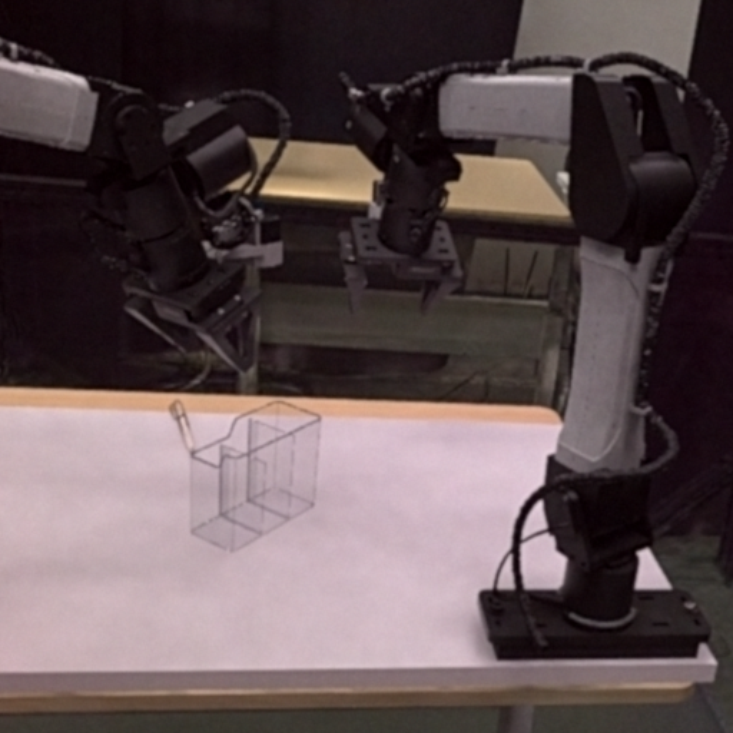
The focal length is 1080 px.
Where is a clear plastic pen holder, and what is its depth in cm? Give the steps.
Location: (251, 478)
Opposite edges: (248, 543), (258, 408)
Apparent size = sqrt((258 - 248)**2 + (543 - 408)**2) = 135 px
Real size ~ 13.9 cm
Depth = focal length * real size / apparent size = 1080 * 13.9 / 135 = 111.2 cm
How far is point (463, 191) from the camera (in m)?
2.33
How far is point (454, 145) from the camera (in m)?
1.03
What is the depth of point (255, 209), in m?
1.02
